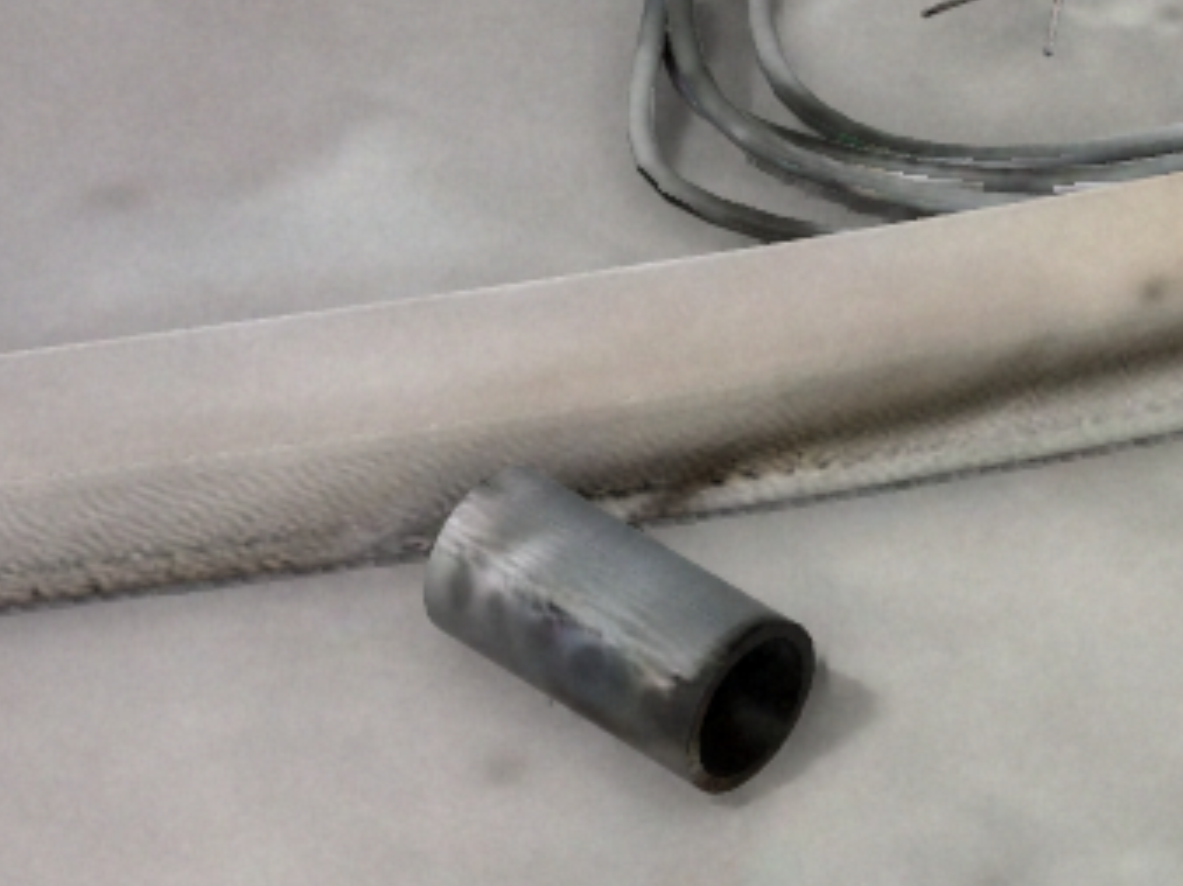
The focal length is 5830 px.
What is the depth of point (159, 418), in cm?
100.6
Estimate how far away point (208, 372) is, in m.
1.013
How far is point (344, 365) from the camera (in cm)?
101.1
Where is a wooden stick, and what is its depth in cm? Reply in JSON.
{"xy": [36, 481], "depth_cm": 100.0}
